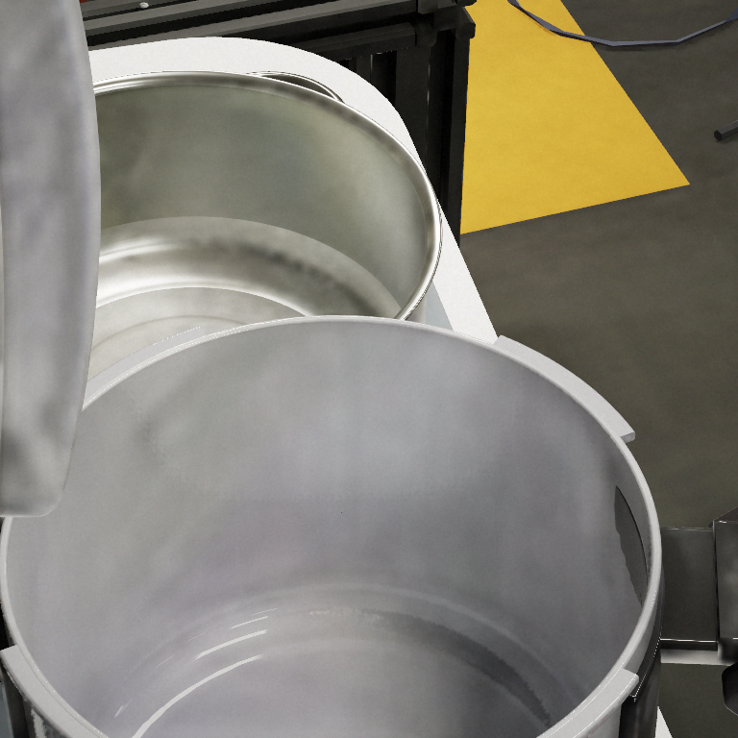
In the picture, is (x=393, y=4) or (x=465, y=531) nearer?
(x=465, y=531)

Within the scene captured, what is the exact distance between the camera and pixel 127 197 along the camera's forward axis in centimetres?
66.8

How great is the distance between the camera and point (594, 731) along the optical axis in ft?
1.500

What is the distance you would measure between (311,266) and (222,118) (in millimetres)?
45

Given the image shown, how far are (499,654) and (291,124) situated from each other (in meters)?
0.155

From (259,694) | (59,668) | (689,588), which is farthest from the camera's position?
(259,694)

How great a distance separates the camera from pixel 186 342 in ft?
1.698

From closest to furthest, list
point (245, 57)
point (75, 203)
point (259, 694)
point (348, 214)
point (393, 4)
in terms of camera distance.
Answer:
1. point (75, 203)
2. point (259, 694)
3. point (348, 214)
4. point (245, 57)
5. point (393, 4)

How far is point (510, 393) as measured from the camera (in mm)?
519

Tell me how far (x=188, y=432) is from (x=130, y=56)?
0.240 m

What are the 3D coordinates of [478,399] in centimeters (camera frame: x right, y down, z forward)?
(2.2, 0.6, 52.6)

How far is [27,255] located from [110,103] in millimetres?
391

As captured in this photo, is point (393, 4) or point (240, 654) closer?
point (240, 654)

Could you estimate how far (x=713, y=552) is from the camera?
487mm

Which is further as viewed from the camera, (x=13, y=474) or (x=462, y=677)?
(x=462, y=677)

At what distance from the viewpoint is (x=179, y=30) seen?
2.708ft

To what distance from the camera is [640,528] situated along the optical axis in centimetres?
49.0

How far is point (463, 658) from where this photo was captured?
56.7 cm

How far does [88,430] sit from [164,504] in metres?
0.036

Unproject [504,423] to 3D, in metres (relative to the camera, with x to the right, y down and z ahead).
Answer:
(0.027, 0.011, 0.525)

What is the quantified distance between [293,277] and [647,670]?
23.0 centimetres

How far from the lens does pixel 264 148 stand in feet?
2.157

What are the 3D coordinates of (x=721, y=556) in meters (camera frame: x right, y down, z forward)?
(0.064, 0.034, 0.484)
